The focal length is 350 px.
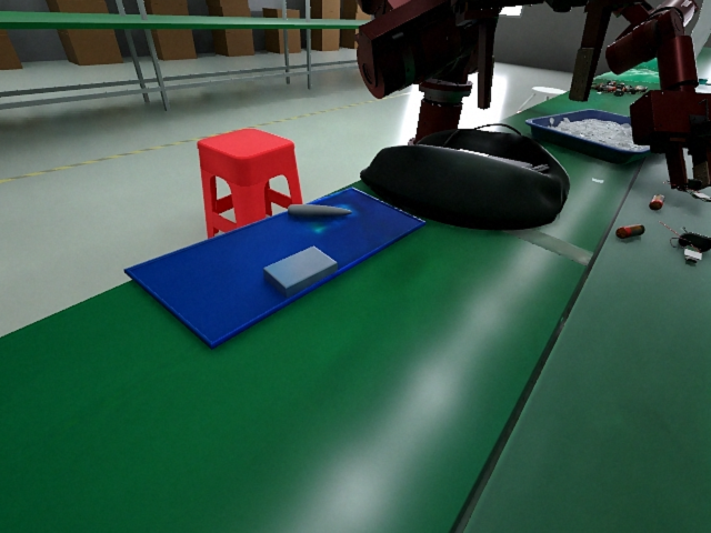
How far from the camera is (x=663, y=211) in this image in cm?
54.6

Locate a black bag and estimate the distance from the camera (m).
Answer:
[476,194], 0.452 m

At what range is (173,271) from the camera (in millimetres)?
354

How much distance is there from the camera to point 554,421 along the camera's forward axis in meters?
0.252

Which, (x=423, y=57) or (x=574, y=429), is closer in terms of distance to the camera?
(x=574, y=429)

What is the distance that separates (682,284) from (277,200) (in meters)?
1.707

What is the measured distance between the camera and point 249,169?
4.553 ft

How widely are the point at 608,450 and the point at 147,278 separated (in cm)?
41.0

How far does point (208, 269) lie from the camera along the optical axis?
360mm

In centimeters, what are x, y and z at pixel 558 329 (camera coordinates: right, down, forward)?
(19.4, 6.0, 33.2)

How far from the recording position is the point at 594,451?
23.6 cm

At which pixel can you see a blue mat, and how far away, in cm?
(217, 292), 33.3 cm

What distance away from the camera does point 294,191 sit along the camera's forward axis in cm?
163.7

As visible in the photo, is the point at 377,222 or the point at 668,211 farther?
the point at 668,211

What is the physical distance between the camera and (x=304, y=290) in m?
0.340

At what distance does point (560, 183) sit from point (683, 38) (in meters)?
0.379

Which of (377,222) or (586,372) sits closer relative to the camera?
(586,372)

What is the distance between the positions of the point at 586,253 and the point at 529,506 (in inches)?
13.06

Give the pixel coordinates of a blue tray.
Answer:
(578, 142)

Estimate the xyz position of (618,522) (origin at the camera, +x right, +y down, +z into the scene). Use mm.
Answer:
(154, 150, 202)
